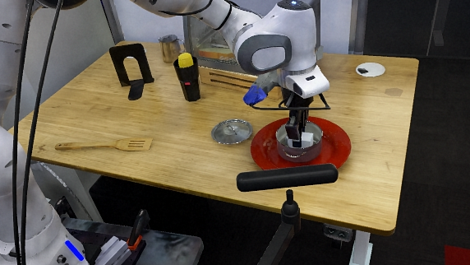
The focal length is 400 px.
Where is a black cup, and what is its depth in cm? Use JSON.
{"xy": [189, 86], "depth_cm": 126.7}
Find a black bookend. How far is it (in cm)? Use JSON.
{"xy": [138, 48], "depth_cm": 134.8}
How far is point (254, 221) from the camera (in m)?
1.986
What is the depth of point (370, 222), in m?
0.853
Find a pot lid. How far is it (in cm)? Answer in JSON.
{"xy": [233, 127], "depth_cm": 116.2}
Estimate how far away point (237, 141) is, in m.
1.115
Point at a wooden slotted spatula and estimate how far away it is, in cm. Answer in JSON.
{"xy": [131, 143], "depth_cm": 117.1}
